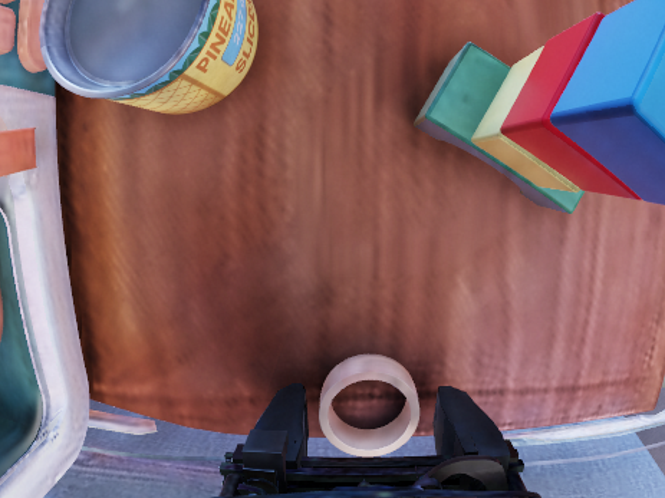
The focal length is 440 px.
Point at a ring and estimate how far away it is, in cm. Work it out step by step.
Location: (362, 442)
Opposite edges: (318, 405), (419, 405)
Size in the image = 419 - 318 = 101 px
Actual size ≈ 4.0 cm
Depth = focal length · actual size / size in the image = 440 · 4.0 / 101 = 17.4 cm
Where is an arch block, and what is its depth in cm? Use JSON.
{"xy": [474, 79], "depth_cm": 12.8}
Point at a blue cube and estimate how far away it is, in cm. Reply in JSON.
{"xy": [659, 62], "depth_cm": 4.6}
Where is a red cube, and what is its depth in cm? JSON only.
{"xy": [562, 151], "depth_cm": 8.5}
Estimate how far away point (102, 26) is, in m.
0.109
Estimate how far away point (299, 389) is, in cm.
16.8
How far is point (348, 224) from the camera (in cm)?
17.0
